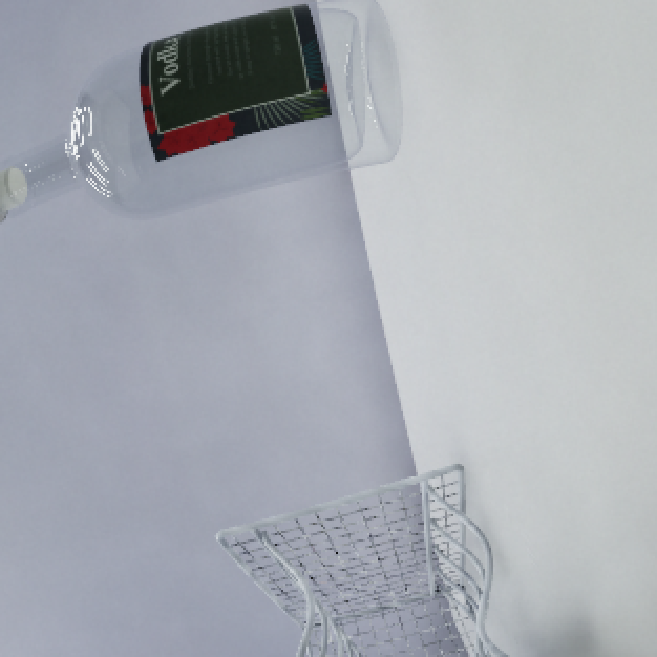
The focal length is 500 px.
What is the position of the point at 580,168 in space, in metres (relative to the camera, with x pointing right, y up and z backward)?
(0.048, 0.032, -0.084)

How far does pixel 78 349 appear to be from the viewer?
0.510m

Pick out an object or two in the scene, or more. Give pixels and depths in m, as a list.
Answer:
- clear bottle (286, 112): 0.203 m
- wire wine rack (422, 481): 0.264 m

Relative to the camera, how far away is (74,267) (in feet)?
1.633

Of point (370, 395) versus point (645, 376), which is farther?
point (370, 395)

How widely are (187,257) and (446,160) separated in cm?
38.2

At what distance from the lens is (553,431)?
12.7cm

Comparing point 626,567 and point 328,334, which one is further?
point 328,334

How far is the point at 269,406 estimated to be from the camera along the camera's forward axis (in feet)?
1.729

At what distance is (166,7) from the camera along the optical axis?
0.461 m

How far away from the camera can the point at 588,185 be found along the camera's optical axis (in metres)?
0.083

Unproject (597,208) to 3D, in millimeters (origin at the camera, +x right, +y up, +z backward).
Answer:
(50, 24, -82)

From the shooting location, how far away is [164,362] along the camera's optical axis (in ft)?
1.692

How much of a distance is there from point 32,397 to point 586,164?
1.964 ft

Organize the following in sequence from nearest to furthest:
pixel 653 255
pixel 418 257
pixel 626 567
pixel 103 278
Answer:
pixel 653 255 → pixel 626 567 → pixel 418 257 → pixel 103 278

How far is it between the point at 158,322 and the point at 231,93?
0.354m

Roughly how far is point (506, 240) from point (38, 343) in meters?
0.538

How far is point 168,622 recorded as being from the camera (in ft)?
1.841
